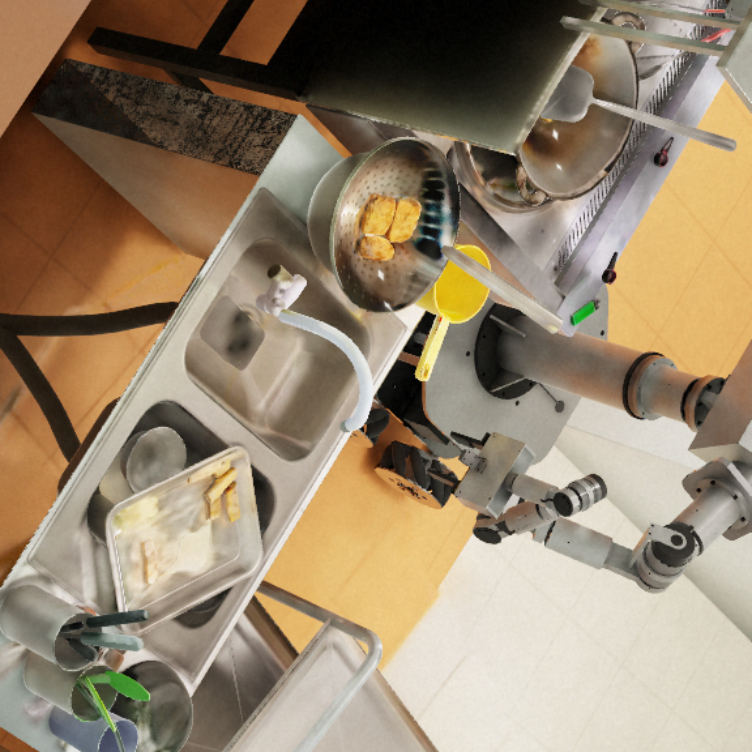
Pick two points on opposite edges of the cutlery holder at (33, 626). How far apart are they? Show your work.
Real size ≈ 9.7 cm
Opposite edges: (36, 652), (63, 600)
Size in the image = √((63 - 36)² + (652 - 600)²) = 59 px
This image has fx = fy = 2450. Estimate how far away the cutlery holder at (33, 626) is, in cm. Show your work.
Depth = focal length × real size / size in the image = 2450 × 9.7 / 59 = 402.8 cm
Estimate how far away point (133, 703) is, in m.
4.284
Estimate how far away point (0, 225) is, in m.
4.794
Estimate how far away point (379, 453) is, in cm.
565.2
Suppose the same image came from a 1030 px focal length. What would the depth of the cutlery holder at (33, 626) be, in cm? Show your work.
Depth = focal length × real size / size in the image = 1030 × 9.7 / 59 = 169.3 cm
